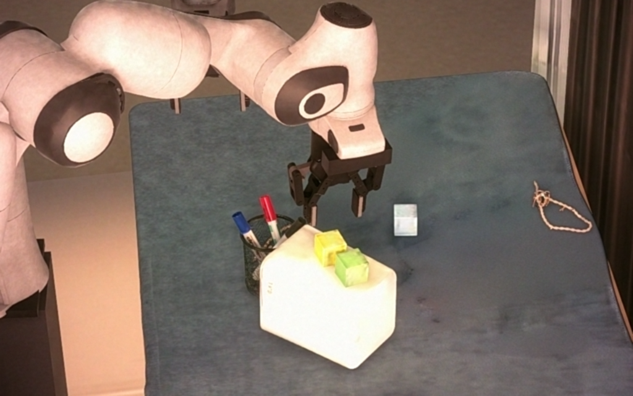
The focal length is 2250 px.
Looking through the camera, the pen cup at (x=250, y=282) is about 3.33 metres away.
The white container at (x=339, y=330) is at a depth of 3.13 metres.
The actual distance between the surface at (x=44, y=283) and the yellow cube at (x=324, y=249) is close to 0.46 metres.
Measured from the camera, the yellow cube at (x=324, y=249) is 3.13 metres away.
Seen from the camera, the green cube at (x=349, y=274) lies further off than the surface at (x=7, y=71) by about 0.50 metres.
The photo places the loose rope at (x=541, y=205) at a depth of 3.46 metres.
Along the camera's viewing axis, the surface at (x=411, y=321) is 3.26 metres out.
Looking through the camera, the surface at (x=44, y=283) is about 3.33 metres away.
